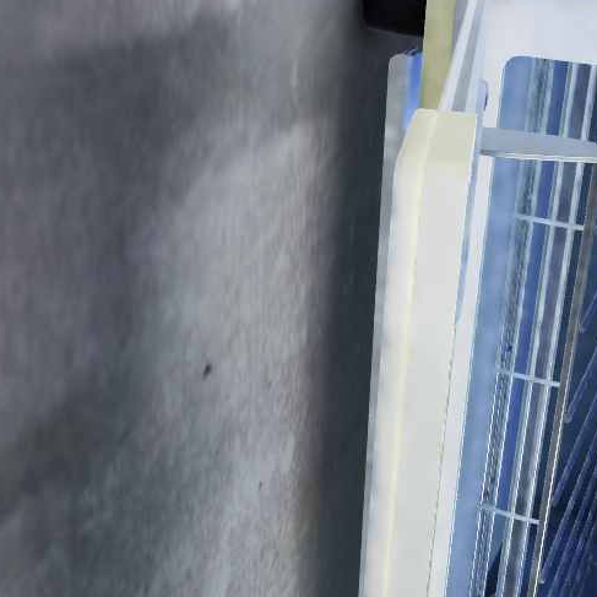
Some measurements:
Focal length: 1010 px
Q: Camera-to-point (457, 152) range? Measure in cm.
A: Measured from the camera, point (457, 152) is 9.8cm away.
Q: What distance separates point (213, 220) from the camera? Measure in cm.
A: Point (213, 220) lies at roughly 22.3cm from the camera.
Q: Quick one: how much further out is point (332, 390) than point (117, 563)? Measure in cm.
A: Point (332, 390) is more remote from the camera than point (117, 563) by 10.1cm.
